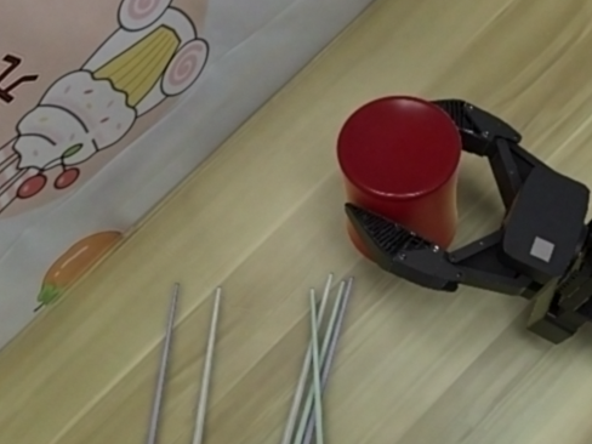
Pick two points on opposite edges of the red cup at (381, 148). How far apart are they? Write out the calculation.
True size ≈ 9.2 cm
Edge pixels: (341, 128), (455, 185)
Apparent size = sqrt((455 - 341)^2 + (185 - 128)^2) = 127 px
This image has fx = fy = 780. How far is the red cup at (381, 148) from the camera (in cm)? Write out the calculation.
Depth = focal length * true size / apparent size = 780 * 9.2 / 127 = 56.5 cm
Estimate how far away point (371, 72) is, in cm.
83.0
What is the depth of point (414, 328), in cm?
74.1
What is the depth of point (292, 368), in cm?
74.5
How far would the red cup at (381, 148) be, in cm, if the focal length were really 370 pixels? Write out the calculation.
Depth = focal length * true size / apparent size = 370 * 9.2 / 127 = 26.8 cm
